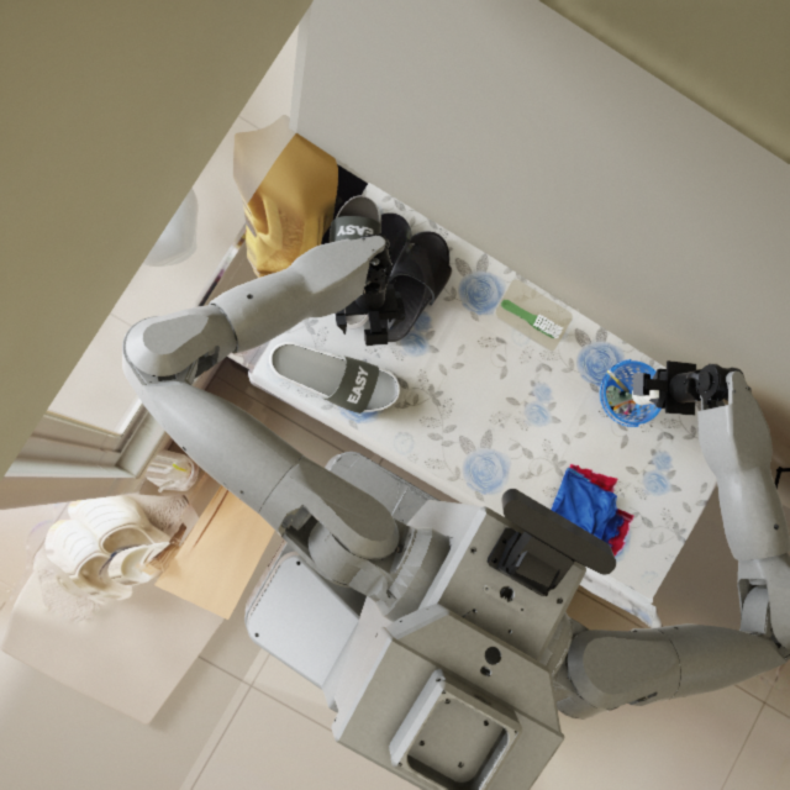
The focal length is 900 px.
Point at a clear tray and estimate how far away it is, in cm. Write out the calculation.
Location: (543, 301)
Edges: (503, 292), (570, 333)
Apparent span = sqrt((570 - 503)**2 + (333 - 292)**2) = 79 px
Actual span ~ 17.6 cm
Distance from the camera = focal length * actual span / apparent span = 900 * 17.6 / 79 = 200.5 cm
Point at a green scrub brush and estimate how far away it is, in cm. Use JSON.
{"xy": [536, 324], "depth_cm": 202.1}
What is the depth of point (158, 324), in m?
1.402
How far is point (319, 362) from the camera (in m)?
1.943
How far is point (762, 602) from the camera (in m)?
1.579
